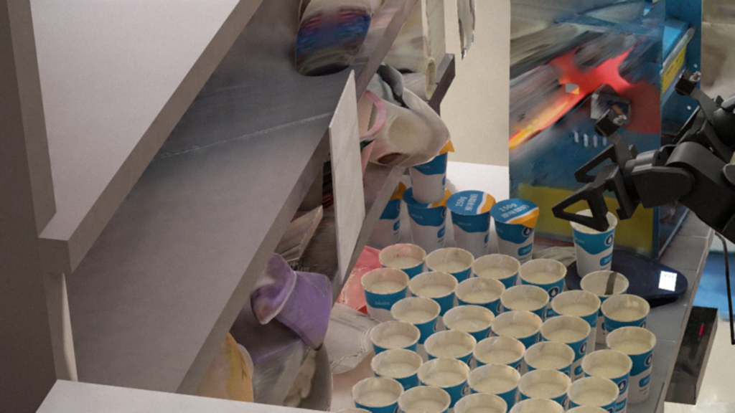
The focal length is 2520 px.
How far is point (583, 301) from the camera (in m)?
3.645
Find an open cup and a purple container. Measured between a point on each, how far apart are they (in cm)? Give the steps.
Open cup: pixel (596, 387), depth ≈ 345.2 cm
Purple container: pixel (294, 307), depth ≈ 328.6 cm
Difference across the image ≈ 42.5 cm
Depth difference = 345.2 − 328.6 = 16.6 cm
Distance = √(difference across the image² + depth difference²) = √(42.5² + 16.6²) = 45.6 cm
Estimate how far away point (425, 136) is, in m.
3.724
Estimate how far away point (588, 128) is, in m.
3.792
